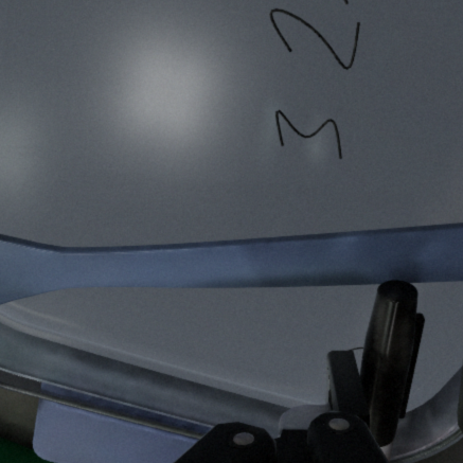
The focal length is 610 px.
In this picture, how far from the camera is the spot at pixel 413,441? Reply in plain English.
The camera is 189 millimeters from the spot at pixel 413,441.

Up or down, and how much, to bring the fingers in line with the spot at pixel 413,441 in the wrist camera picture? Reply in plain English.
That's 28 millimeters down, gripper frame.

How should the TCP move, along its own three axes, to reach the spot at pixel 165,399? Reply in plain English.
68 millimeters to the left, 13 millimeters down and 13 millimeters forward, gripper frame.

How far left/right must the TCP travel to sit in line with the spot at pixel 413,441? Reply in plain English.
That's 8 millimeters to the right.

